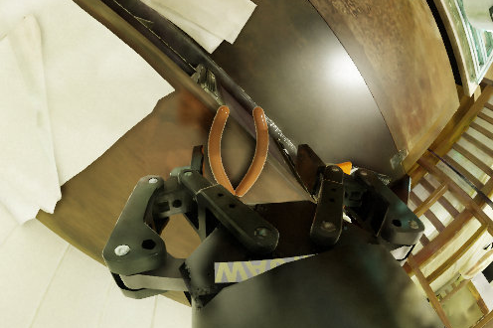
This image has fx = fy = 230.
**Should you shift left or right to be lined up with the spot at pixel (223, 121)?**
Left

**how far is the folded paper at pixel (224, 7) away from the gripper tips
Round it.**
About 0.31 m

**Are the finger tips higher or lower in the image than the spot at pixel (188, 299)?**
Higher

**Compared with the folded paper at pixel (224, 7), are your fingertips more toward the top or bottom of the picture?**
Bottom

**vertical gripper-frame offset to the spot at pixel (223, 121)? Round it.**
Up by 0.02 m

